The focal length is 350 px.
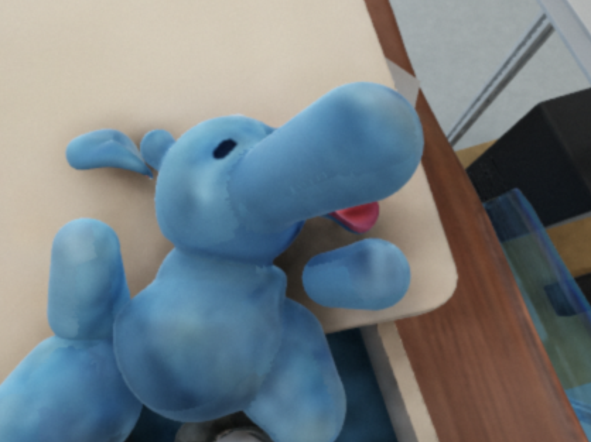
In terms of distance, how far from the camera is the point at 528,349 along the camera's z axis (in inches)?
7.13

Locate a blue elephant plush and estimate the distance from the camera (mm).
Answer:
(256, 341), 64 mm

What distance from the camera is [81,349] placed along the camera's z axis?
0.211ft

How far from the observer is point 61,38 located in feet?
0.379

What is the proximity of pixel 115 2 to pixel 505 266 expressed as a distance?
215 millimetres

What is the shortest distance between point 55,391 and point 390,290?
0.058 meters

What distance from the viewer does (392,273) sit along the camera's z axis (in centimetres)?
5.9

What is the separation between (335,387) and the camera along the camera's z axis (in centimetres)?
7.1

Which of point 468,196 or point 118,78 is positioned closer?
point 118,78

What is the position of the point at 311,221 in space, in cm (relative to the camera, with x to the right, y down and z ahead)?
(0.4, 0.0, 9.6)

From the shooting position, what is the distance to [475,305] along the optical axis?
187mm

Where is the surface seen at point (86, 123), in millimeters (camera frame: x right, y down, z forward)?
(-66, -31, 107)

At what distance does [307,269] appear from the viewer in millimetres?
72

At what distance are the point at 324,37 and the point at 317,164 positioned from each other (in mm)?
85

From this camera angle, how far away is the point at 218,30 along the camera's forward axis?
11.3 cm

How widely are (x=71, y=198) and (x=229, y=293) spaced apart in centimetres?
6.8

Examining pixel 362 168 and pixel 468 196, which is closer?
pixel 362 168

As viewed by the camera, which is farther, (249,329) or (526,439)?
(526,439)
